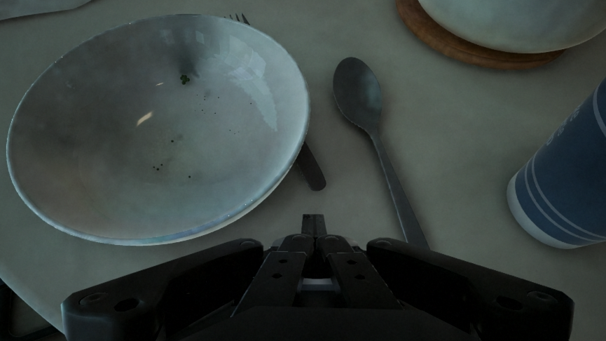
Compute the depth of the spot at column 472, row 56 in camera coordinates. Roughly 11.3 inches
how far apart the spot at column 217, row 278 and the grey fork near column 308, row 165 Roughly 5.4 inches
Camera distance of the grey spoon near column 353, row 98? Roughly 10.5 inches
